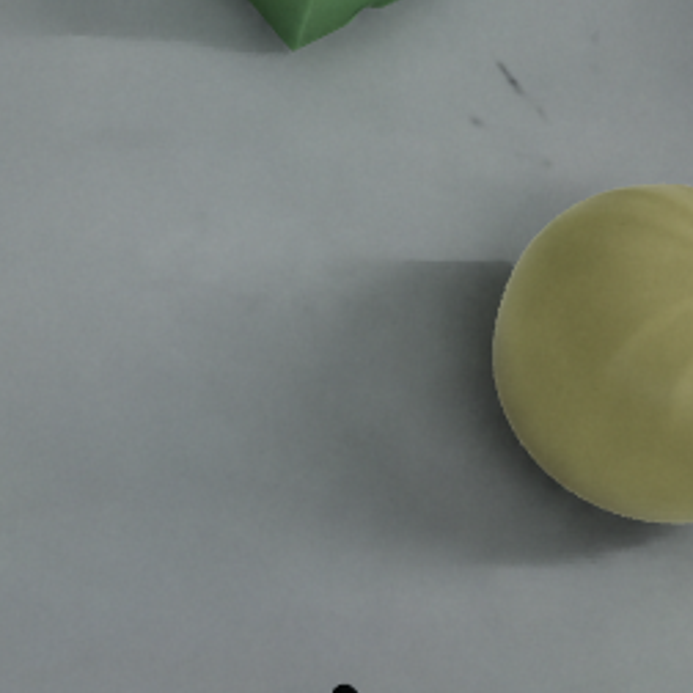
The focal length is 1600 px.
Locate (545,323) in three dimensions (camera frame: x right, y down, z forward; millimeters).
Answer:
(30, -4, 243)

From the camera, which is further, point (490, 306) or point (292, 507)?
point (490, 306)

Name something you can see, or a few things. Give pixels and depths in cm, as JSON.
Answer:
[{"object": "yellow bun", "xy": [666, 411], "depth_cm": 23.5}]

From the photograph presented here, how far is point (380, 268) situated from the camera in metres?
0.272

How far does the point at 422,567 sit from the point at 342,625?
0.054 ft

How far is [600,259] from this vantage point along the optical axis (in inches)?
9.51

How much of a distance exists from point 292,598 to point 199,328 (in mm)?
47

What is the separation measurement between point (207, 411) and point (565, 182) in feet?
0.275

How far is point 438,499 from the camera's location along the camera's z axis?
0.254 m

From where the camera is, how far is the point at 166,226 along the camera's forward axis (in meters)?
0.264

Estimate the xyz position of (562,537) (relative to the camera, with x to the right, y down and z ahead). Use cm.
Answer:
(3.5, 3.1, 25.6)

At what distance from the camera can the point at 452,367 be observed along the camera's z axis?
266 mm

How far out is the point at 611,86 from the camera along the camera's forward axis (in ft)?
1.001

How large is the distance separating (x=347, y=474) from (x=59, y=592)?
0.049 m

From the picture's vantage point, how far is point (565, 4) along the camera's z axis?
1.024 ft

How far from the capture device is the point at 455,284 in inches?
10.79
